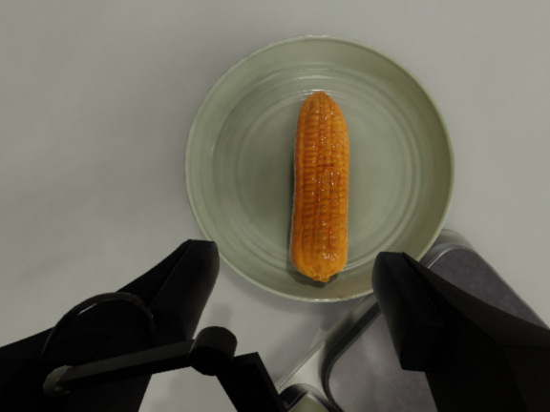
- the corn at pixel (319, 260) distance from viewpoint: 161 millimetres
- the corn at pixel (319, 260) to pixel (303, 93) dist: 136 millimetres
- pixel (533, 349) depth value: 51 millimetres
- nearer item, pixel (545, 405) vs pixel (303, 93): pixel (545, 405)
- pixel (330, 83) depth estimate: 207 millimetres
